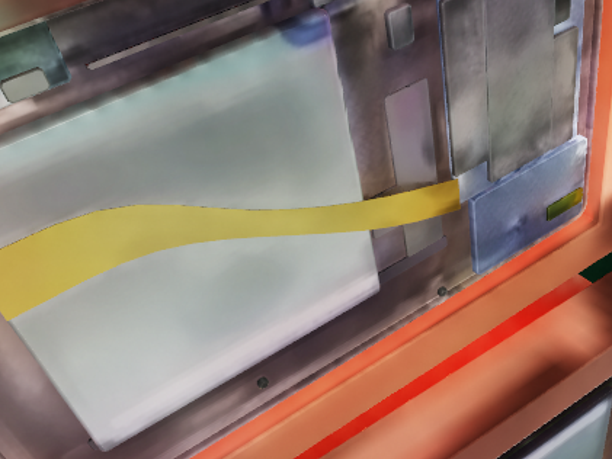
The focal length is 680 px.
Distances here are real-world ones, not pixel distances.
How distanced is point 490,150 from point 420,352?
0.09 m

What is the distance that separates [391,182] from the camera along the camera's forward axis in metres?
0.25

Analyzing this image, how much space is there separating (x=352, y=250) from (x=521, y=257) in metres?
0.10

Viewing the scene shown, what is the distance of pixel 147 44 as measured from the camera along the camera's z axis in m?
0.18

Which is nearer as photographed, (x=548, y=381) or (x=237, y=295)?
(x=237, y=295)

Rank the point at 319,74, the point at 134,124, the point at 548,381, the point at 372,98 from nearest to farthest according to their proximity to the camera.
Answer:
the point at 134,124, the point at 319,74, the point at 372,98, the point at 548,381

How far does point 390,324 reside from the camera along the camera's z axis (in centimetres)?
28.7

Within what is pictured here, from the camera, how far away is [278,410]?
269 mm

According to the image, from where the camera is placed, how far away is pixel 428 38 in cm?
22.6

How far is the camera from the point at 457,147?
0.25 metres

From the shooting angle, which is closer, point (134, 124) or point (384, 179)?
point (134, 124)

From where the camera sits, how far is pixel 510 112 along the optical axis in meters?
0.26

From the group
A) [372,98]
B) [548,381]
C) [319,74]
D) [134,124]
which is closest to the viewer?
[134,124]

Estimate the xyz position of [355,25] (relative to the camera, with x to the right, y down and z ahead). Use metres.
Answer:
(0.015, -0.063, 0.210)

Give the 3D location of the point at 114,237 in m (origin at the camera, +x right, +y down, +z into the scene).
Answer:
(-0.054, 0.002, 0.197)

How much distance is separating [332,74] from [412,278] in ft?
0.34

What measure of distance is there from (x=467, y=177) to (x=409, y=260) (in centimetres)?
4.0

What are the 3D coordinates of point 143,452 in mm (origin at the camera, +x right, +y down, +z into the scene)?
(-59, 82, 250)

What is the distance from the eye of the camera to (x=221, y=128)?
0.651 feet

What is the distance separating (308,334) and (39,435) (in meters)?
0.10

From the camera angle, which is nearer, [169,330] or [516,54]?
[169,330]

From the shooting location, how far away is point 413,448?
28.0cm

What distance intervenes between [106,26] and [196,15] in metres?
0.02
